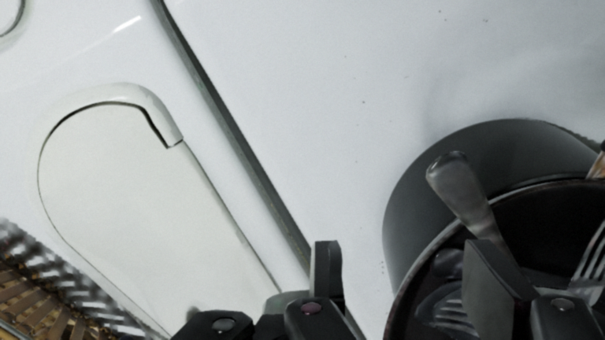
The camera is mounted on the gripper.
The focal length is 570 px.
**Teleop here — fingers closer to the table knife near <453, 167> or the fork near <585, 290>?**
the table knife

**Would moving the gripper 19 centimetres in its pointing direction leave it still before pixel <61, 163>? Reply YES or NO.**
YES

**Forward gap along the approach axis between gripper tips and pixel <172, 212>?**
roughly 27.3 centimetres

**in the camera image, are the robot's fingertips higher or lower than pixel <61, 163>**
lower

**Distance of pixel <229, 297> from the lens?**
roughly 48.7 centimetres

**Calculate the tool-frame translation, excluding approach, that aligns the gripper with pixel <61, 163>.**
20.6 centimetres left, 4.1 centimetres down

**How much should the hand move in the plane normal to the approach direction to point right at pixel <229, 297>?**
8.6 centimetres left, 16.6 centimetres down

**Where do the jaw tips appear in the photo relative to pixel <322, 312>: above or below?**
above

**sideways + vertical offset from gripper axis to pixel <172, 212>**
12.7 centimetres left, 8.4 centimetres down

